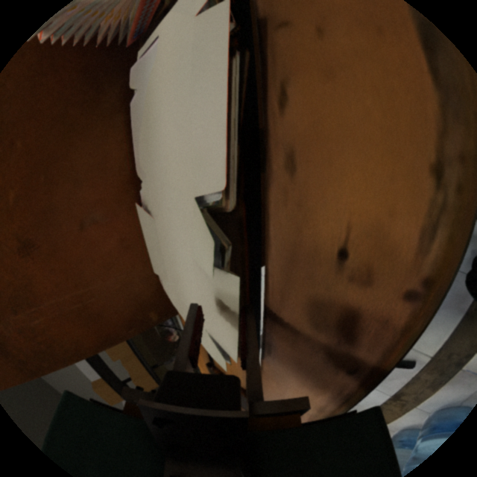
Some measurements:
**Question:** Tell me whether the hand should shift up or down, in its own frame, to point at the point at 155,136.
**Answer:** In gripper coordinates, pointing straight at the point at 155,136 requires the gripper to move up.

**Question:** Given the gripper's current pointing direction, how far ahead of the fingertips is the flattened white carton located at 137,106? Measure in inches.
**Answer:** Roughly 4.4 inches.

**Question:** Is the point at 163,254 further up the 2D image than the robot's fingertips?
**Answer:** Yes.

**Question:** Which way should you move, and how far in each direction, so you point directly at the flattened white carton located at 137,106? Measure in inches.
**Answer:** The move is 3.7 inches left and 6.0 inches up.

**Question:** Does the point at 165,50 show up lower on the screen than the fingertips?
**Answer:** No.

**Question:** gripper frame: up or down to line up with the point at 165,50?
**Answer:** For pointing at the point at 165,50, the required vertical shift in the gripper's frame is up.

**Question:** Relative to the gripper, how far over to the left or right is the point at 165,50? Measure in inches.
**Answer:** 1.5 inches left or so.

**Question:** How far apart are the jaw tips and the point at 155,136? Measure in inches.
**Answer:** Close to 5.6 inches.

